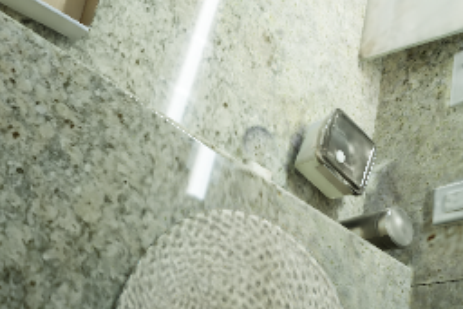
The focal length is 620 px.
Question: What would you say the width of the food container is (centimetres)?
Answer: 13.5 cm wide.

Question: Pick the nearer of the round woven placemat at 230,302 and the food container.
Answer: The round woven placemat is closer.

